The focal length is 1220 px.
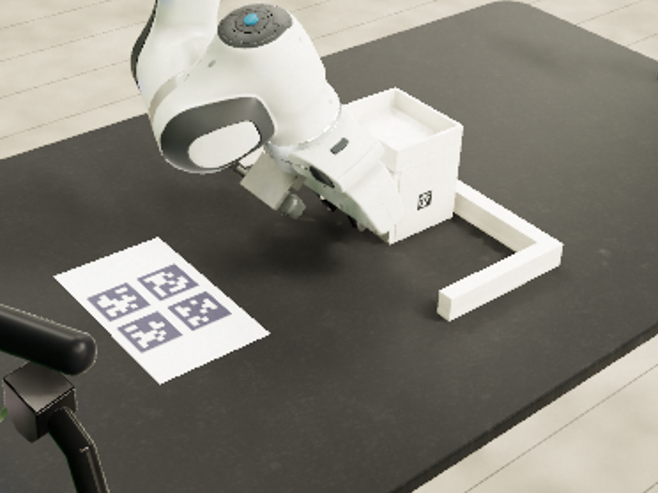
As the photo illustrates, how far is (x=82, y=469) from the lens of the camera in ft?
2.422

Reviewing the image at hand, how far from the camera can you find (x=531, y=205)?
1426 millimetres

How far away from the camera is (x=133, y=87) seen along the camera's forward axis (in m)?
3.207

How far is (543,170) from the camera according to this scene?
1.495 meters

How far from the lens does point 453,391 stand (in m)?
1.150

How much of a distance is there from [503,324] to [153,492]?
15.91 inches

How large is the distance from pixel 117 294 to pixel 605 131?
698 millimetres

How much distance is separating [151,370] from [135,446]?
0.330 ft

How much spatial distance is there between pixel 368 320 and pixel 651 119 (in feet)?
1.980

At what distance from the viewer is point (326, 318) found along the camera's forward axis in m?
1.232

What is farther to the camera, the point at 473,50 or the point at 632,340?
the point at 473,50

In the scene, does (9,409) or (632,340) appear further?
(632,340)

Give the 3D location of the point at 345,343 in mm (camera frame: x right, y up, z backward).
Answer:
(17, -95, -1201)

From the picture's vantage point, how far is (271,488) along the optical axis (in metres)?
1.039

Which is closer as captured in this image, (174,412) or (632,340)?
(174,412)

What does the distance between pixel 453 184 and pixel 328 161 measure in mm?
218

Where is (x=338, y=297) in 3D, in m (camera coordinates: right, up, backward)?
(0.010, -0.053, -1.262)

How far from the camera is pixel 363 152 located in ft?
3.951

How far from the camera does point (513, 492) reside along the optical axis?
2.062 metres

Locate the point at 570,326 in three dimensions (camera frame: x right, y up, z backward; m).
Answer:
(0.246, -0.081, -1.240)

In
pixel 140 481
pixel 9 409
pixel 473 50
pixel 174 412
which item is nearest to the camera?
pixel 9 409

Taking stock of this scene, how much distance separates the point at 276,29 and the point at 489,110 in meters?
0.557

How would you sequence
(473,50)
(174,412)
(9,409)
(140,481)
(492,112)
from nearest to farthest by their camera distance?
(9,409) < (140,481) < (174,412) < (492,112) < (473,50)
